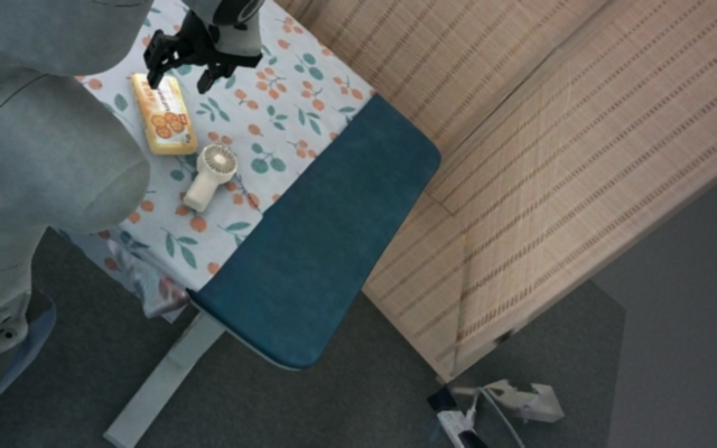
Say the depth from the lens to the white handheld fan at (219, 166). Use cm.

Approx. 120.5 cm.

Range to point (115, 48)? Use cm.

Approx. 58.3 cm.

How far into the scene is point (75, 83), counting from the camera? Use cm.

Approx. 67.2 cm.

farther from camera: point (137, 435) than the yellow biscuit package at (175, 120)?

Yes.

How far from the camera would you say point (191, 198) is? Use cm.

Approx. 115.4 cm.

